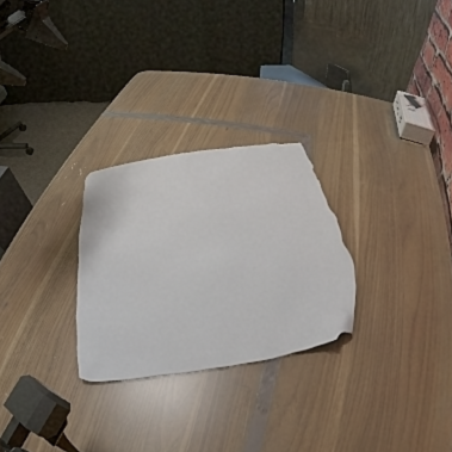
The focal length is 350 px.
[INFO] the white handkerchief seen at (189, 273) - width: 40 cm
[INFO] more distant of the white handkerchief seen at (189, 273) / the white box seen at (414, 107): The white box
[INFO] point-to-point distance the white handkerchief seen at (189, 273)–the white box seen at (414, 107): 61 cm
